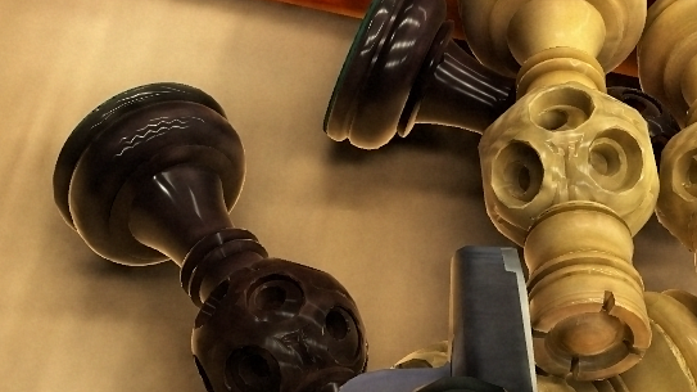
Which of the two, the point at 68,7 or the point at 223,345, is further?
the point at 68,7

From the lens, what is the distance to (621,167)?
0.192 m

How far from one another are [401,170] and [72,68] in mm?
57

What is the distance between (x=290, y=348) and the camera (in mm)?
175

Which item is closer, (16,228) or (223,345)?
(223,345)

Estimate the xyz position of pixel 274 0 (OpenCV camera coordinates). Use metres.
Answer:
(-0.013, -0.034, 0.253)

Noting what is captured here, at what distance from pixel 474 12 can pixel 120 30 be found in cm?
6.2

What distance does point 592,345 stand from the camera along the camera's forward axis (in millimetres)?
177

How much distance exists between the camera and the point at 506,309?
0.146m

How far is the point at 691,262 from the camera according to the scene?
0.743 feet

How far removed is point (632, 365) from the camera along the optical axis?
18.0cm

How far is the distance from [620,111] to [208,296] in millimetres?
60

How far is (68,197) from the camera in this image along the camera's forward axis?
207mm

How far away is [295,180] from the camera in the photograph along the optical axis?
0.757ft

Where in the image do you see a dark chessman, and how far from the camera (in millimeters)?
(403, 22), 214 millimeters

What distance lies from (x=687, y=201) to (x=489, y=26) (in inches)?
1.81

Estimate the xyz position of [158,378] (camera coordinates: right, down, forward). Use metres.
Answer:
(-0.027, 0.026, 0.209)
